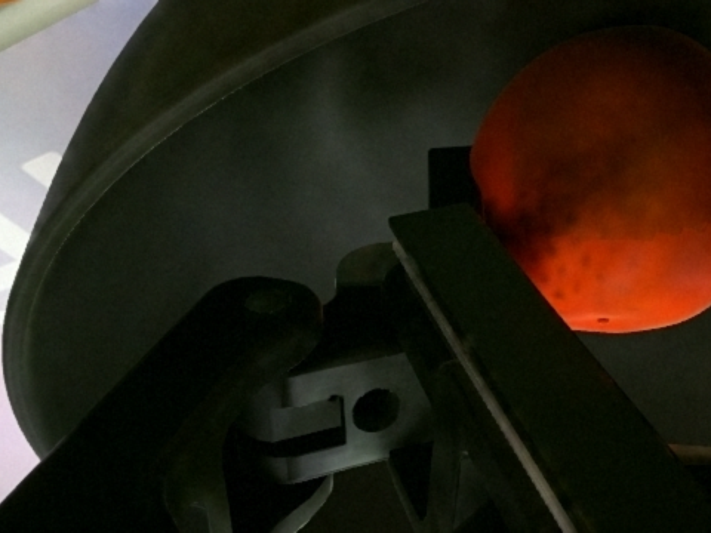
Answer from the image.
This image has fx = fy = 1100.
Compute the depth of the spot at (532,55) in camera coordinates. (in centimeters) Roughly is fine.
approx. 17 cm
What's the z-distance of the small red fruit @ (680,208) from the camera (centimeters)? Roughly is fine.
approx. 14 cm
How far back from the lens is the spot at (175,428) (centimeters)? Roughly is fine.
approx. 10 cm
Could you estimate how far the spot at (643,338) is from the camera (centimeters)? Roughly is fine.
approx. 22 cm
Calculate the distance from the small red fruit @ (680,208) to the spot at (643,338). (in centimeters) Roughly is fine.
approx. 9 cm
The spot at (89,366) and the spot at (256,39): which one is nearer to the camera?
the spot at (256,39)
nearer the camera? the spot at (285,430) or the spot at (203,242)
the spot at (285,430)
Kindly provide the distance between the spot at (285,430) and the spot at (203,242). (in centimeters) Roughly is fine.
approx. 7 cm
